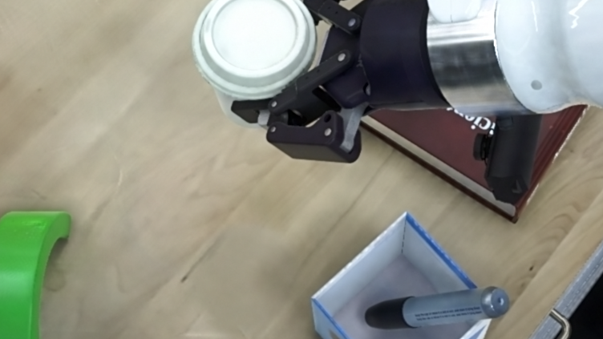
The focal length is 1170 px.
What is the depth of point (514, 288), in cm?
88.9
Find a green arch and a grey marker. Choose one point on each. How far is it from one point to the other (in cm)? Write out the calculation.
Green arch: pixel (18, 280), depth ≈ 82.6 cm
Grey marker: pixel (440, 304), depth ≈ 79.7 cm
Offset across the image ≈ 29.7 cm
Depth offset = 82.6 − 79.7 = 2.9 cm
Total distance = √(offset across the image² + depth offset²) = √(29.7² + 2.9²) = 29.8 cm
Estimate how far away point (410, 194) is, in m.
0.925
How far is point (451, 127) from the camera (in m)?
0.911
